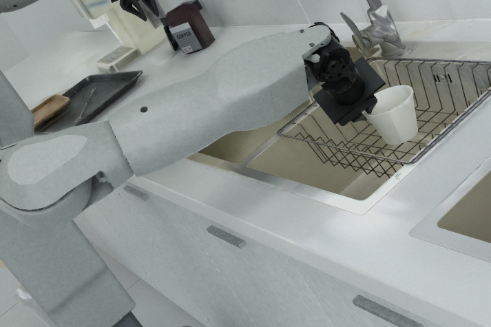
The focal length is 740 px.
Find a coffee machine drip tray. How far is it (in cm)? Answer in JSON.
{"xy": [129, 54], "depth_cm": 236.7}
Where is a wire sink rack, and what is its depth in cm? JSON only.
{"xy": [428, 148], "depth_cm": 104.7}
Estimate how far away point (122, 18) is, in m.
2.334
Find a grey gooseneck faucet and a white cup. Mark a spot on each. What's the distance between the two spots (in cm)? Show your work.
Grey gooseneck faucet: at (379, 28), depth ≈ 137.3 cm
White cup: at (399, 116), depth ≈ 122.1 cm
Difference across the image ≈ 17.4 cm
Depth difference = 137.3 - 122.1 = 15.2 cm
Straight-line distance = √(difference across the image² + depth difference²) = √(17.4² + 15.2²) = 23.1 cm
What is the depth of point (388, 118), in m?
1.222
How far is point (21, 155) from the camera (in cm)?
97.1
